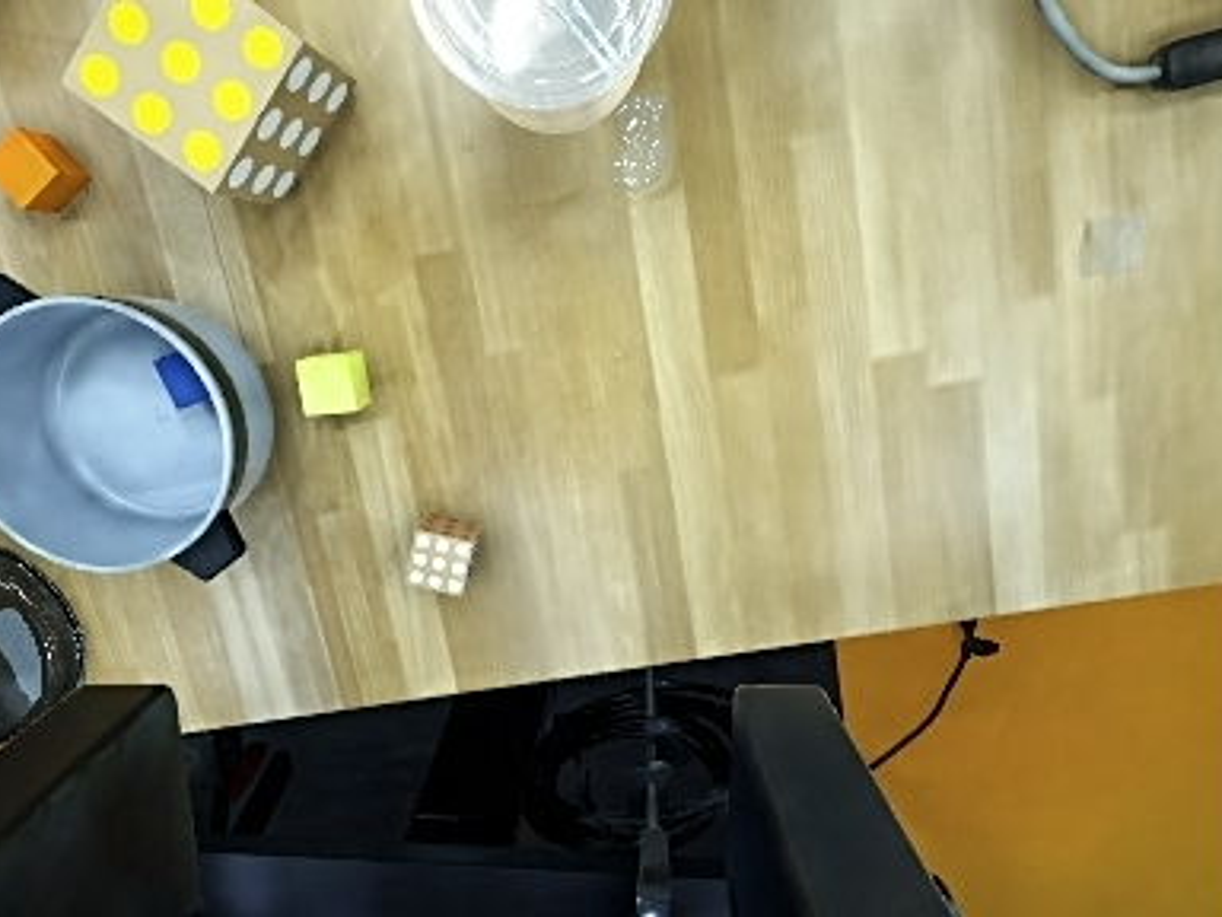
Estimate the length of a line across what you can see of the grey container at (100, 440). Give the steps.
True span ~ 12.8 cm
Opposite edges: (78, 569), (124, 296)
Span in the image = sqrt((124 - 78)**2 + (569 - 296)**2) = 277 px
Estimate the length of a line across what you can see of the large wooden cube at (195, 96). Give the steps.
True span ~ 6.9 cm
Opposite edges: (156, 152), (260, 8)
Span in the image = sqrt((260 - 156)**2 + (152 - 8)**2) = 178 px
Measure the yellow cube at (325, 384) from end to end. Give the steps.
True span ~ 3.2 cm
Opposite edges: (299, 389), (365, 378)
Span in the image = sqrt((365 - 299)**2 + (389 - 378)**2) = 67 px
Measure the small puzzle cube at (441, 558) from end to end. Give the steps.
True span ~ 4.0 cm
Opposite edges: (435, 588), (451, 515)
Span in the image = sqrt((451 - 435)**2 + (588 - 515)**2) = 75 px
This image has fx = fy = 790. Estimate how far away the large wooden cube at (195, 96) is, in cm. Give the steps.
Distance = focal length * true span / span in the image = 790 * 6.9 / 178 = 30.6 cm
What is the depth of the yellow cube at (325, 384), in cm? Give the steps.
Distance = focal length * true span / span in the image = 790 * 3.2 / 67 = 37.7 cm
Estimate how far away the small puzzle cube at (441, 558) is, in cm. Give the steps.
Distance = focal length * true span / span in the image = 790 * 4.0 / 75 = 42.1 cm
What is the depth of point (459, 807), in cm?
58.6
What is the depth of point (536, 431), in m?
0.408
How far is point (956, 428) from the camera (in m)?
0.404
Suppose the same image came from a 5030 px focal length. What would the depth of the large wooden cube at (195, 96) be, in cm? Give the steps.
Distance = focal length * true span / span in the image = 5030 * 6.9 / 178 = 195.0 cm
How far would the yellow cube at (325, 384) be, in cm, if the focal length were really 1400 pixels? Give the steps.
Distance = focal length * true span / span in the image = 1400 * 3.2 / 67 = 66.9 cm
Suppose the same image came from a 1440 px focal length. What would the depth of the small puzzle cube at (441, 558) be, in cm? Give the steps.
Distance = focal length * true span / span in the image = 1440 * 4.0 / 75 = 76.8 cm
